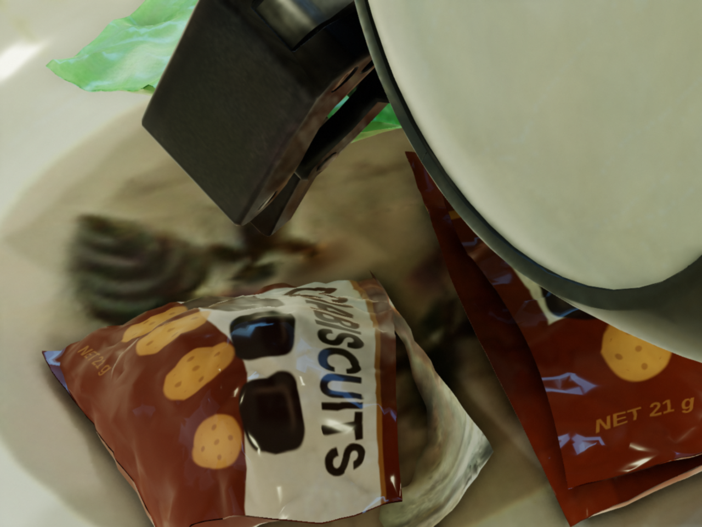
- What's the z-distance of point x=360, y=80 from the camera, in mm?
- about 473 millimeters
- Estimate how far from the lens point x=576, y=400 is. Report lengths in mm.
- about 530 millimeters
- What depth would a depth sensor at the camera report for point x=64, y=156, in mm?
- about 633 millimeters
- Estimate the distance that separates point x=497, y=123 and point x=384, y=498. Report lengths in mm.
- about 256 millimeters
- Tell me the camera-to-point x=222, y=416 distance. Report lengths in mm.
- about 529 millimeters
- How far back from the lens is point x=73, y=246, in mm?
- about 614 millimeters
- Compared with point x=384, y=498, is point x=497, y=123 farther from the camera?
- no
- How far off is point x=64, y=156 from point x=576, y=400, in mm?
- about 159 millimeters
